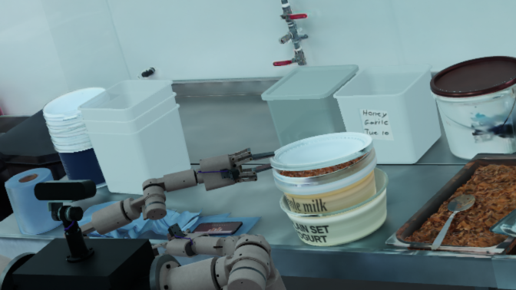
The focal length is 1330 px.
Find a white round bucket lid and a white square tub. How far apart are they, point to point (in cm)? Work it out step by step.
White round bucket lid: at (286, 156), depth ≈ 362.7 cm
White square tub: at (380, 115), depth ≈ 393.2 cm
Offset in the image plane ≈ 29.4 cm
Depth offset = 393.2 − 362.7 = 30.5 cm
Distance = √(offset in the image plane² + depth offset²) = √(29.4² + 30.5²) = 42.4 cm
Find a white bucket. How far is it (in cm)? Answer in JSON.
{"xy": [485, 122], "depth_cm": 381.1}
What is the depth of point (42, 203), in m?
4.127
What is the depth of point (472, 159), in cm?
374.5
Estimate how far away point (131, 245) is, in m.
3.150
